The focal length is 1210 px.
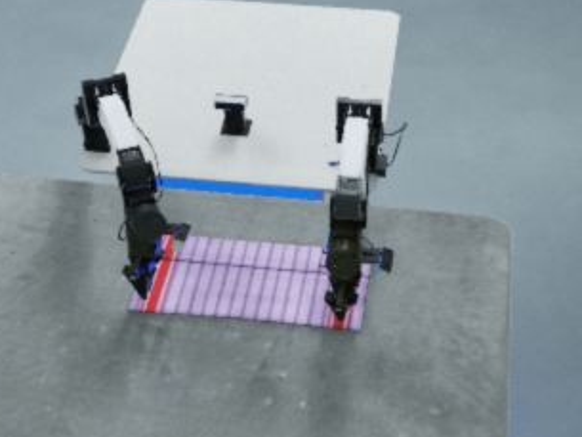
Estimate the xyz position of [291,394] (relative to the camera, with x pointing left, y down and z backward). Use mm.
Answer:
(0, 317, -2172)

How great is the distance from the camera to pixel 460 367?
2216 mm

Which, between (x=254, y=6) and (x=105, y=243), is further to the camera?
(x=254, y=6)

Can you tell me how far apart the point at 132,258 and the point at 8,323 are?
0.283 meters

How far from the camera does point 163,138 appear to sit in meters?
2.762

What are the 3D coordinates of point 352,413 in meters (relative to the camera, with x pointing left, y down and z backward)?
(-0.109, 0.346, -2.136)

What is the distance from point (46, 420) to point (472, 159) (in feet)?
7.004

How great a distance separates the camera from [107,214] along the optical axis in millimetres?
2566

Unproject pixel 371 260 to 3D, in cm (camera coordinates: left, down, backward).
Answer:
(-14.4, 7.6, -217.1)

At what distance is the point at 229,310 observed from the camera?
2.333 meters

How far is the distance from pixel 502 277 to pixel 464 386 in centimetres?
30.7

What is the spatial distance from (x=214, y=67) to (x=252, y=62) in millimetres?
95

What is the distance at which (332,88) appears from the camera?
289.5cm

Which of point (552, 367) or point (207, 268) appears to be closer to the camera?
point (207, 268)

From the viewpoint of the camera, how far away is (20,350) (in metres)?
2.266

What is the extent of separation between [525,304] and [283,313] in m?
1.282

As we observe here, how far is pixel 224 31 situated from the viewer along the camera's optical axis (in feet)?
10.125

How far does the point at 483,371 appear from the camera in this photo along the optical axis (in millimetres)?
2208

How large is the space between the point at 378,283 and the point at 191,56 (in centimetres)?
91.2

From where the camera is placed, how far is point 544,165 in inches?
153.44

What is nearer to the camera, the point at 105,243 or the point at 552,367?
the point at 105,243
